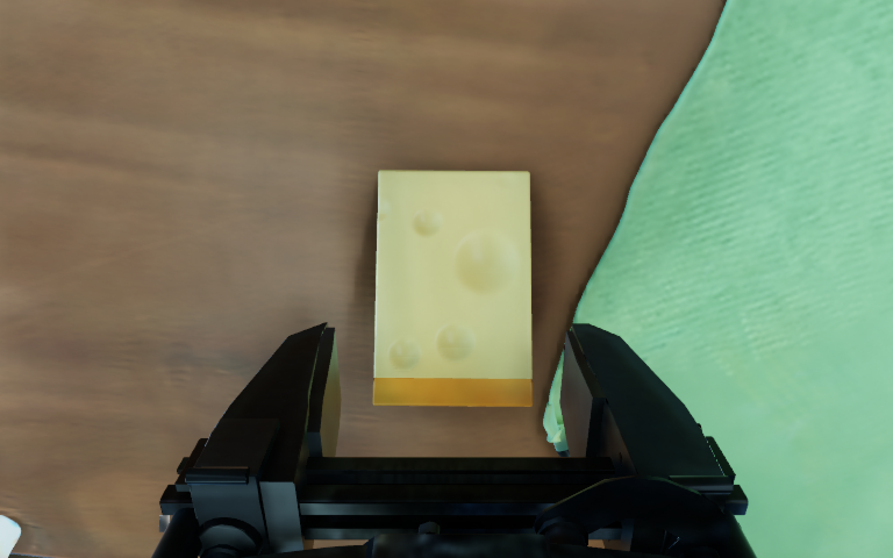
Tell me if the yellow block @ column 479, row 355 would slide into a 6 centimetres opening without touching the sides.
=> Yes
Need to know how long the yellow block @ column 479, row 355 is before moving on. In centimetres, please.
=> Approx. 5.5 centimetres
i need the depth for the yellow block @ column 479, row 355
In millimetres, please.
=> Approx. 140 millimetres
